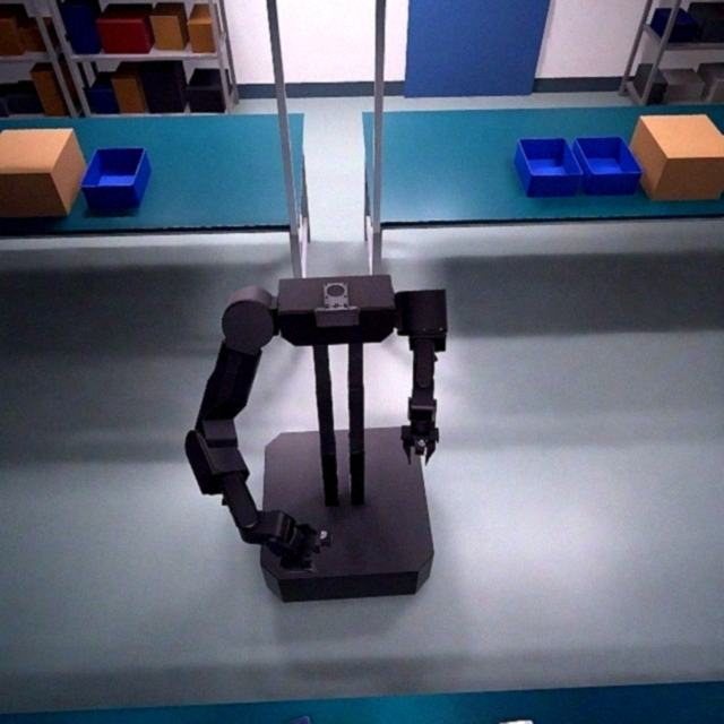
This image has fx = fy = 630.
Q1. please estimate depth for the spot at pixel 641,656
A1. about 2.20 m

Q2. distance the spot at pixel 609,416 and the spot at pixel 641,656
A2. about 1.05 m

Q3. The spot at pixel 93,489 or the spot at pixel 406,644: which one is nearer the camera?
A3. the spot at pixel 406,644

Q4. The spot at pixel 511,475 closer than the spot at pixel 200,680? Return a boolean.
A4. false

